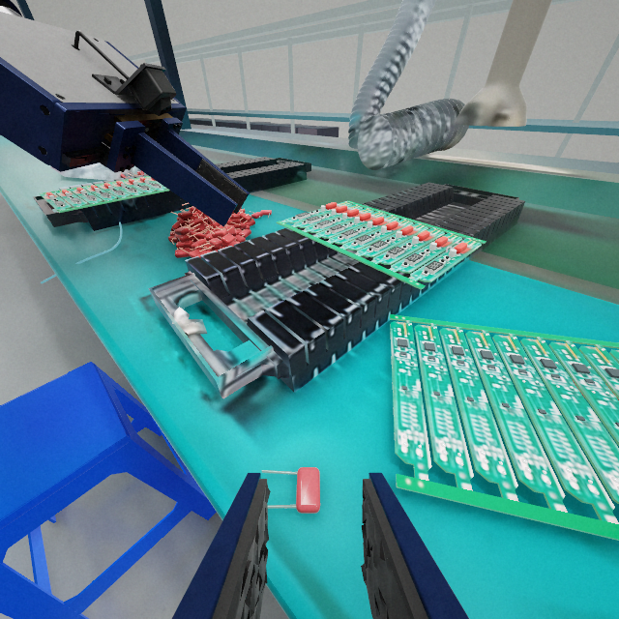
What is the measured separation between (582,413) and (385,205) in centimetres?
27.2

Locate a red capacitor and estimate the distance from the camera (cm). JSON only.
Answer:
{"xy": [309, 484], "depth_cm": 11.0}

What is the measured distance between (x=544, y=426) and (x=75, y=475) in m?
0.579

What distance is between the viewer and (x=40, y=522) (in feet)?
1.259

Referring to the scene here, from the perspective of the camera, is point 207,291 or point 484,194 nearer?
point 207,291

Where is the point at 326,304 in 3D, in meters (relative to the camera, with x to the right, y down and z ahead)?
(0.011, -0.003, 0.166)

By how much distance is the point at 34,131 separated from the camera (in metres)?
0.163

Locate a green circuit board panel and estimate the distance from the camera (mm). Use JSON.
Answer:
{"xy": [435, 389], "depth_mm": 144}

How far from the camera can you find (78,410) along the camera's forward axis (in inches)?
18.39

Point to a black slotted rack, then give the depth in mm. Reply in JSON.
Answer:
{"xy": [285, 287], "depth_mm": 217}

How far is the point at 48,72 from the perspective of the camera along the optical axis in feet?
0.543

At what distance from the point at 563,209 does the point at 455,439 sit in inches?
20.18

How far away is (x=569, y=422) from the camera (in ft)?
0.420

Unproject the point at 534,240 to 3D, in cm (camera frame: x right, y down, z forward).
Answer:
(28.7, -8.8, 32.8)

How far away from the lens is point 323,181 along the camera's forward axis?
569 mm

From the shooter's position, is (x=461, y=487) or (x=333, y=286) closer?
(x=461, y=487)

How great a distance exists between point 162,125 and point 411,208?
290mm

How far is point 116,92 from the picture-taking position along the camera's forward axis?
198 mm

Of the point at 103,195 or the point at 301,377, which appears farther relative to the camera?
the point at 103,195

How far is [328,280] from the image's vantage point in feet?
0.617
